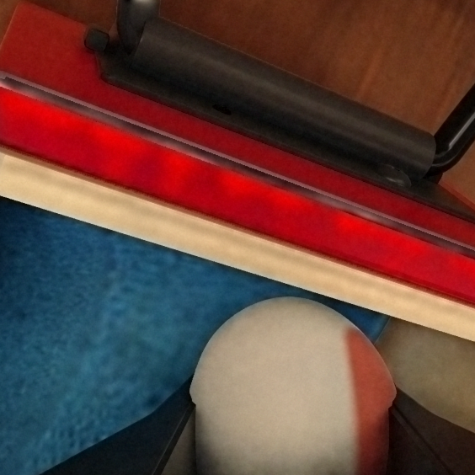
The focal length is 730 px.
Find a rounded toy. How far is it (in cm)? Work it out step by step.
Position in the image: (277, 386)
Opposite edges: (192, 401), (392, 401)
Apparent size = 392 - 192 = 200 px
Actual size ≈ 3.4 cm
Depth = focal length * actual size / apparent size = 730 * 3.4 / 200 = 12.4 cm
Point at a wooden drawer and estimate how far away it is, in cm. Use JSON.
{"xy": [184, 174], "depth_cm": 10.6}
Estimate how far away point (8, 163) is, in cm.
9.8
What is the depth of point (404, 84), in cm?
20.3
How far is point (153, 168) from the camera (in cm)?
10.5
